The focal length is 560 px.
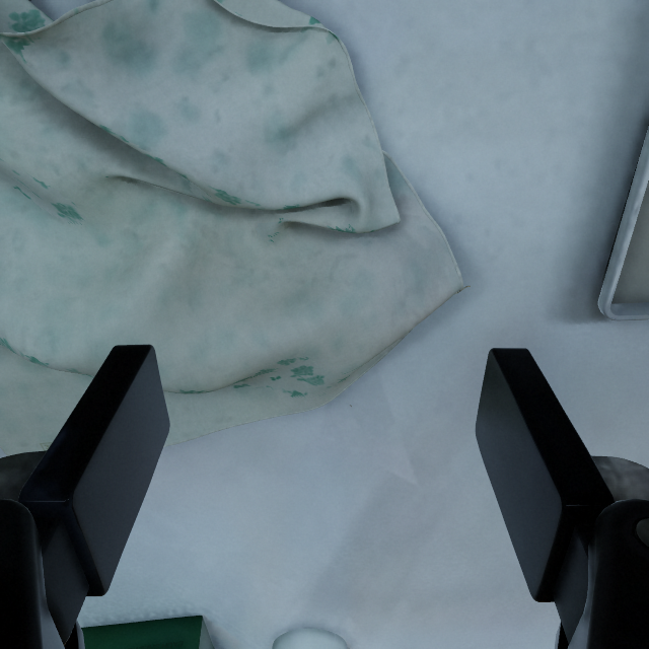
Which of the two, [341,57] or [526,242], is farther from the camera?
[526,242]

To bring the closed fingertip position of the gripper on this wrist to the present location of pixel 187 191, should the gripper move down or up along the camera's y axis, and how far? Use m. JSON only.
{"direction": "up", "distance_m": 0.070}

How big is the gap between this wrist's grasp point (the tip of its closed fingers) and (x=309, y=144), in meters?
0.156

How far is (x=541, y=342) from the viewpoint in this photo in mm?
311

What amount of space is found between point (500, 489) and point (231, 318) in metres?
0.198

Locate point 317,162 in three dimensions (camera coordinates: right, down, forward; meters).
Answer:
(-0.003, -0.070, 0.241)

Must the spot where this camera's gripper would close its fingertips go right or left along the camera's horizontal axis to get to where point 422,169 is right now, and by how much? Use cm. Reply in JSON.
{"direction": "right", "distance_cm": 4.6}

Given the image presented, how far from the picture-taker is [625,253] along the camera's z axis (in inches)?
10.08

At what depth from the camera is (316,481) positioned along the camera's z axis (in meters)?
0.369

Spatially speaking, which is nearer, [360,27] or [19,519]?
[19,519]

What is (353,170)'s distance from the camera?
0.241 meters

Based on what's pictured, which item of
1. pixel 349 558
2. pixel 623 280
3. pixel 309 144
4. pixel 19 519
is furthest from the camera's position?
pixel 349 558

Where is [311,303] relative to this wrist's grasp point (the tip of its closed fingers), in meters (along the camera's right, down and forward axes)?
(-0.006, -0.019, 0.157)

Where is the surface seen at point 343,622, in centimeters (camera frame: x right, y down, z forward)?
(1.5, 24.3, 45.7)

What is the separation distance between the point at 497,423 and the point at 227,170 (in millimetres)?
172

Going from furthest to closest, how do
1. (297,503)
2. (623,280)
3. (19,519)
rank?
(297,503), (623,280), (19,519)

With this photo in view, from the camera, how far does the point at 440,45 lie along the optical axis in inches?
9.13

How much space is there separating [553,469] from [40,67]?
215 mm

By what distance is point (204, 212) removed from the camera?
265mm

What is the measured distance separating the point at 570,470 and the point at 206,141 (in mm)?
195

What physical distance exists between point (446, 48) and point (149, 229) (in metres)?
0.156

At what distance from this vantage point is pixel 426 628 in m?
0.462

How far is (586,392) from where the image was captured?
33.0 cm

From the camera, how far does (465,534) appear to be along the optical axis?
0.399 meters

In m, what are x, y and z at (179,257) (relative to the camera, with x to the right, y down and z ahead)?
(-0.068, -0.032, 0.262)

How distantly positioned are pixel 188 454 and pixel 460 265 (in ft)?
0.675

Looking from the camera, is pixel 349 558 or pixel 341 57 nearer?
pixel 341 57
